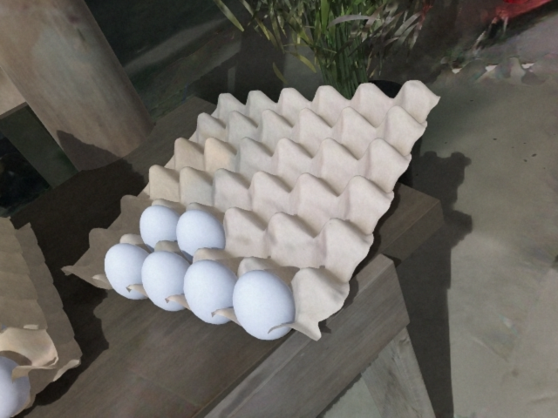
At what distance from the camera does point (34, 337) appear? Measure in inches. Roughly is fine. Reply in plain English.
Its depth is about 14 in.
Has the white eggs at (260, 297) got more than 20 in of space between it and the camera?
No.
I want to know how far the egg at (189, 228) is from the camera. Measure in inches. Roughly is fine. Reply in plain English.
Its depth is about 15 in.
i need the depth for point (33, 260)
Measure in inches. Roughly is fine. Reply in plain English.
20 in.
I need the depth offset of point (309, 131) relative to point (358, 253), please. Measure in inches. Roughly is fine. Reply in plain English.
It's 5 in deeper.
How far away from the viewer does point (24, 239) sit? Measure in inches. Roughly is fine. Reply in plain English.
Somewhere near 21 in.
